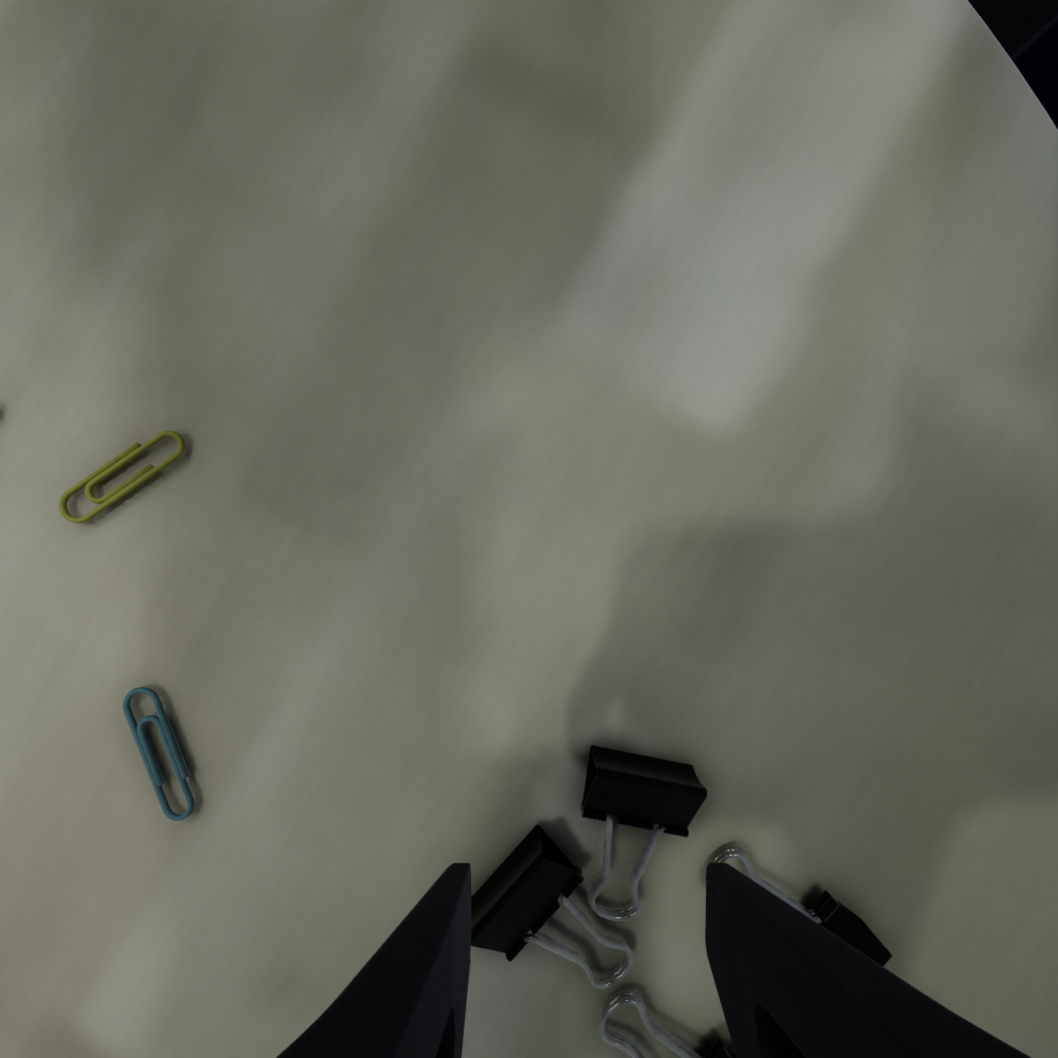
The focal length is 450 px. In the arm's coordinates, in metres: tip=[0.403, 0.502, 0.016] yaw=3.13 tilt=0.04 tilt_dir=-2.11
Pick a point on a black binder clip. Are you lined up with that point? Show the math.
Black binder clip: at (517, 887)
Spot straight below the gripper: (561, 756)
Gap right in the image ≈ -0.011 m
Gap up in the image ≈ -0.023 m
Image right, in the arm's axes = (cos(yaw), sin(yaw)) = (cos(3.13), sin(3.13)) = (-1.000, 0.012)
Image up, in the arm's axes = (-sin(yaw), cos(yaw)) = (-0.012, -1.000)
Move = gap right × image right + gap up × image up = -0.011 × (-1.000, 0.012) + (-0.023) × (-0.012, -1.000) = (0.011, 0.023) m
New position = tip + move = (0.403, 0.502) + (0.011, 0.023) = (0.414, 0.525) m
Distance to move = √(0.011² + 0.023²) = 0.025 m
Lined up (within 0.02 m)? 0.025 ≥ 0.02, so no
